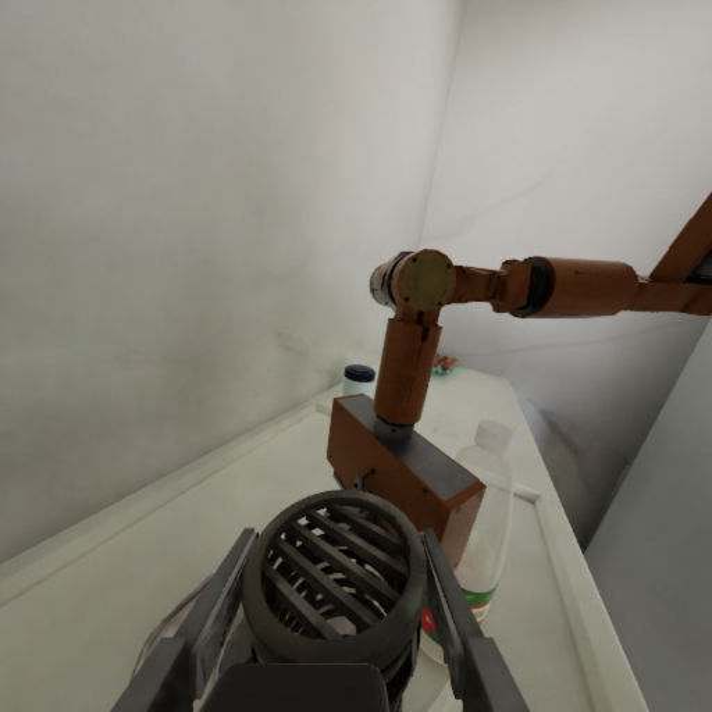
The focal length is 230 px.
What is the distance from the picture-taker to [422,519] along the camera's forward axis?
15.5cm

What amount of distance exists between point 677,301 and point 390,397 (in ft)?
1.088

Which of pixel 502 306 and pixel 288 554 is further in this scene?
pixel 502 306

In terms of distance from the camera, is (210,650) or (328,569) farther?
(328,569)

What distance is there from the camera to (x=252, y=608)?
0.070 metres

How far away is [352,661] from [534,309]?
26.8 centimetres

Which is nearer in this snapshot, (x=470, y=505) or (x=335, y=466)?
(x=470, y=505)

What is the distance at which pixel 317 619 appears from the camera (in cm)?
7.1

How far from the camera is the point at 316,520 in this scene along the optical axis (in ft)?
0.366

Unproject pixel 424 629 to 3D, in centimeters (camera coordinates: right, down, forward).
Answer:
(7.2, 28.5, 23.6)

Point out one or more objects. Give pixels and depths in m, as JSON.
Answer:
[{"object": "dark grey cage filter", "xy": [267, 594], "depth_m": 0.094}]

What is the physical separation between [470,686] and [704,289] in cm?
40.4

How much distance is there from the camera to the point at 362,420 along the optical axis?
22.0 centimetres

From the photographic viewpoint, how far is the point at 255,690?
2.9cm

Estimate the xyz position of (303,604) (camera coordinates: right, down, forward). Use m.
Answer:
(-0.017, 0.082, 0.075)

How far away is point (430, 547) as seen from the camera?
91mm

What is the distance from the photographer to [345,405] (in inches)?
9.65

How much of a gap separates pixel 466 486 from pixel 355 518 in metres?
0.090
